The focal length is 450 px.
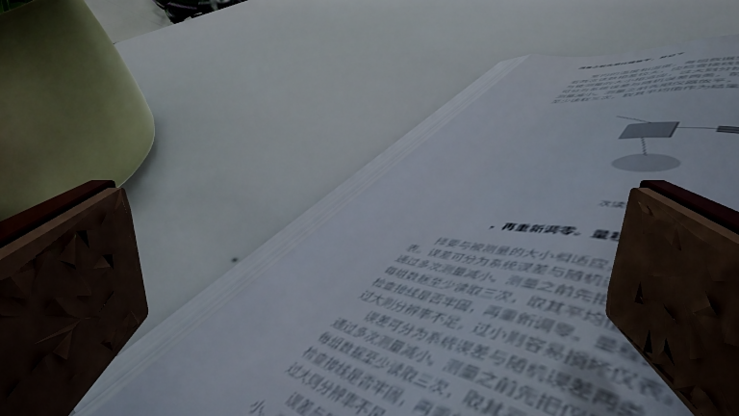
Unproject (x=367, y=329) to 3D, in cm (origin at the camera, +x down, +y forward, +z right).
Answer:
(3.2, 11.8, -0.1)

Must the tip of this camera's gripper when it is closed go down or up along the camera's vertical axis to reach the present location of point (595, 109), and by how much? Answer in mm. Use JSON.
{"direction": "up", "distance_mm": 47}

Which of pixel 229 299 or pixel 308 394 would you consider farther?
pixel 229 299

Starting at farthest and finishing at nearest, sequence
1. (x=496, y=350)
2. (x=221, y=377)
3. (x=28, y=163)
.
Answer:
(x=28, y=163)
(x=221, y=377)
(x=496, y=350)

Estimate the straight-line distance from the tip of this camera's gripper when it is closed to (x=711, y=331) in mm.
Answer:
43

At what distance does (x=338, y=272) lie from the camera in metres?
0.143

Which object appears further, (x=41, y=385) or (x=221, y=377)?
(x=221, y=377)

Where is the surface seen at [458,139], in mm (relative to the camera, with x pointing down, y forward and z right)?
(-30, 198, 39)

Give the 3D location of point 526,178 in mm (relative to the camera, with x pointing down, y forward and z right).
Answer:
(-10, 156, 54)

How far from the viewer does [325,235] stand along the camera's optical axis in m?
0.159

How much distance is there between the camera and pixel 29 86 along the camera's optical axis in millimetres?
160

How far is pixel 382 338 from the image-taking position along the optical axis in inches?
4.47

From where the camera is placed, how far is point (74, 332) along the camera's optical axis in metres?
0.055

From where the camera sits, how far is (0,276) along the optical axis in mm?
44

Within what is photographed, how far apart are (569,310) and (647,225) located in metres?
0.041

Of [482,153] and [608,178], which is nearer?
[608,178]

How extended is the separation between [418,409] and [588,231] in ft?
0.213

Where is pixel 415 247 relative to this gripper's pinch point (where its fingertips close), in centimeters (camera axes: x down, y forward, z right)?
(0.5, 7.1, 1.3)

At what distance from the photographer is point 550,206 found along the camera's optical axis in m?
0.136

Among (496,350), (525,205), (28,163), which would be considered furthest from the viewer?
(28,163)

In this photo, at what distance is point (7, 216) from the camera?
0.559 feet

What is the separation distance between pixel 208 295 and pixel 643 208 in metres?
0.130

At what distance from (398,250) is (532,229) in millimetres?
41

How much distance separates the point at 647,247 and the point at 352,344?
73 mm

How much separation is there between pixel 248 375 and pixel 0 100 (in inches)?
5.12

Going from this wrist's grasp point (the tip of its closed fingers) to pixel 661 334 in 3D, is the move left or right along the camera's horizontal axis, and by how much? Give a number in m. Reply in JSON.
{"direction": "right", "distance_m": 0.038}

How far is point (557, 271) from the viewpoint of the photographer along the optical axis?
11.0 centimetres
